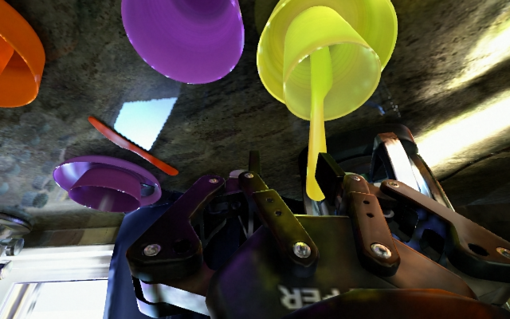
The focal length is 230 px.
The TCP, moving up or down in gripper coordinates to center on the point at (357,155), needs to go 7.1 cm down.
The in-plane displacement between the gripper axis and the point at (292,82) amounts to 1.5 cm to the right and 5.0 cm up.
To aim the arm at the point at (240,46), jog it 3.4 cm to the left and 8.0 cm up.
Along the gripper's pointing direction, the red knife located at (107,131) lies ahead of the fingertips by 18.1 cm.
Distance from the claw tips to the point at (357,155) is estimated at 23.9 cm.
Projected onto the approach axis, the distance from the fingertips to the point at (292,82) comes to 8.0 cm.
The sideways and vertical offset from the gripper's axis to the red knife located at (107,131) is 24.0 cm to the left and 2.9 cm down.
